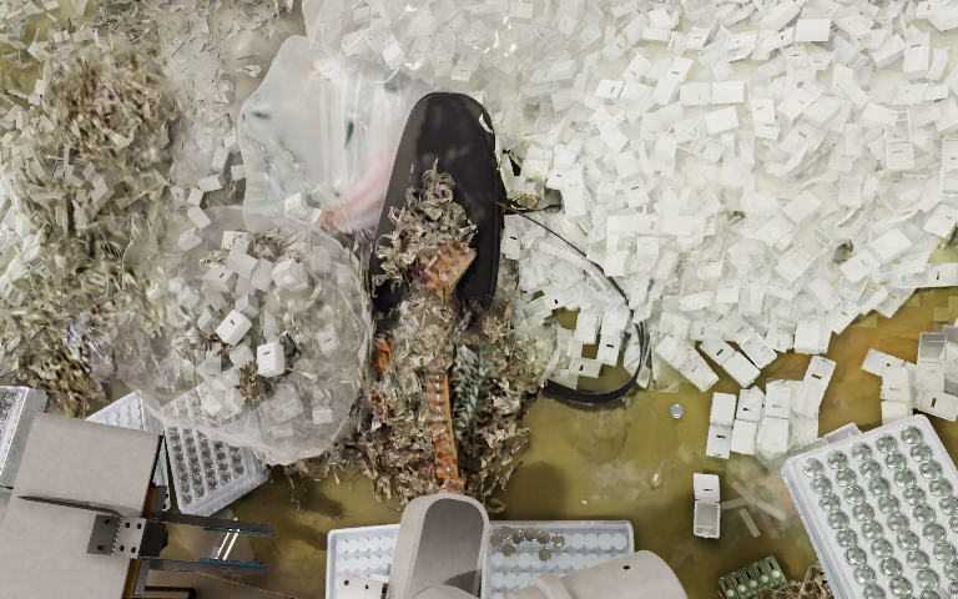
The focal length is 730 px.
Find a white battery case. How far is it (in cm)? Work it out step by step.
Pixel: (705, 522)
Edges: (706, 474), (706, 537)
Size in pixels = 537 - 474 = 63 px
Physical size: about 5.1 cm
Depth = focal length * physical size / size in pixels = 730 * 5.1 / 63 = 59.1 cm
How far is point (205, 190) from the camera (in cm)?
84.9
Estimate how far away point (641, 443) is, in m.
0.63
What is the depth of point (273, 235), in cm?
73.1
